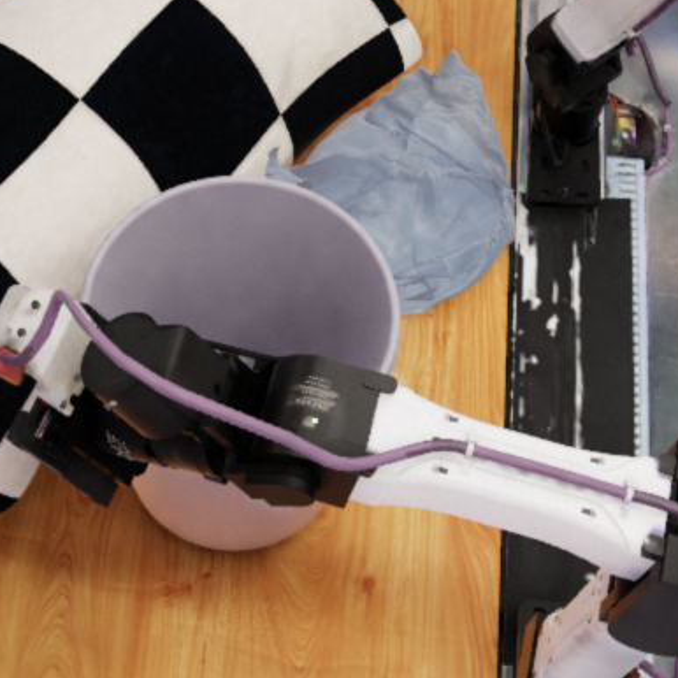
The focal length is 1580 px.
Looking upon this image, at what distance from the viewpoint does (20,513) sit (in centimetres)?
139.9

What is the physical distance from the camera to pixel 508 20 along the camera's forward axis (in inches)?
66.82

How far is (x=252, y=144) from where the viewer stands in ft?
4.681

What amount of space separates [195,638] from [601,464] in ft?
1.771

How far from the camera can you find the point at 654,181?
1.611m

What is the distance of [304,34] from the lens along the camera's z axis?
1452 mm

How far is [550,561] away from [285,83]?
494 millimetres

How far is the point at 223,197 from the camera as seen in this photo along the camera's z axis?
4.166ft

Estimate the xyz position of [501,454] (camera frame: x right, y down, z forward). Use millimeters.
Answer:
(94, 66, 917)

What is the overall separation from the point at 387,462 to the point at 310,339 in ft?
1.731

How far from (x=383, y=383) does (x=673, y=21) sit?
0.925 metres

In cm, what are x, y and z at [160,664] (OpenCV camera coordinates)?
(-15.2, 27.7, 134.7)

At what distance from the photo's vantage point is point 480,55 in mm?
1673

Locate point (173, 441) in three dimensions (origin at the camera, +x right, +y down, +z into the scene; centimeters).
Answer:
(-10.2, 6.3, 96.4)

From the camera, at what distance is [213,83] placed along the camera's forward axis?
4.569 feet

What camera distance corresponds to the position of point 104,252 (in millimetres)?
1215

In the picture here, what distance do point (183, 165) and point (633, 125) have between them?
1.710 ft

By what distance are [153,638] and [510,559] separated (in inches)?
12.67
